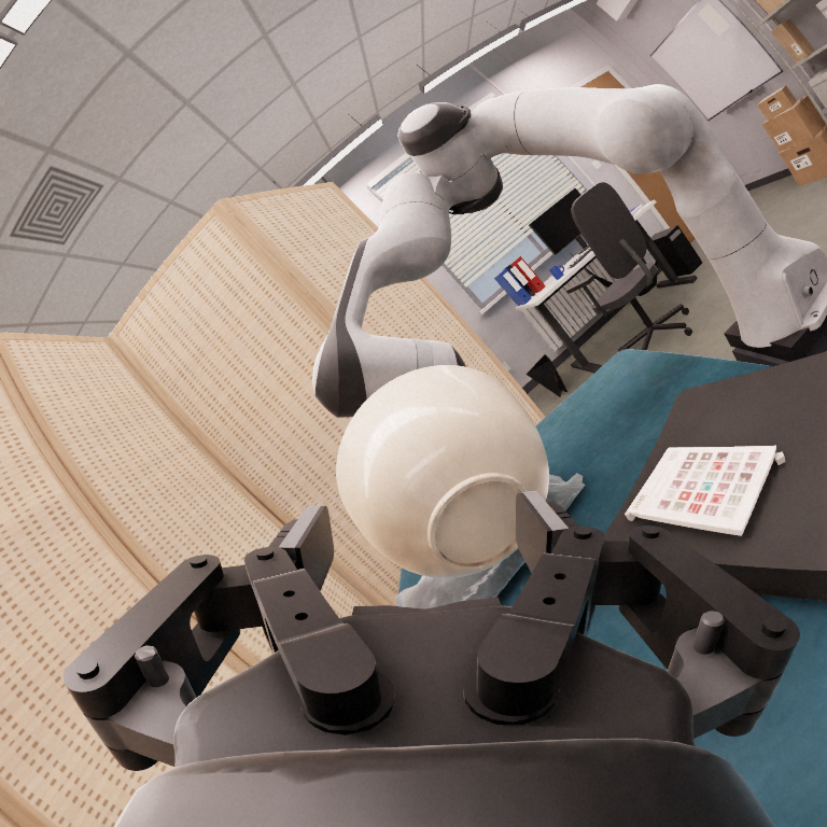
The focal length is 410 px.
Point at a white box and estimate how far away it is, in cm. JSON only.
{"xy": [703, 500], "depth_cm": 30.4}
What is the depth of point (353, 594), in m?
1.080
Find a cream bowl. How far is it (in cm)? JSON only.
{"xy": [411, 447], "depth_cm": 17.3}
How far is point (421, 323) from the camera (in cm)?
118.0
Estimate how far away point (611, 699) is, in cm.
4.5
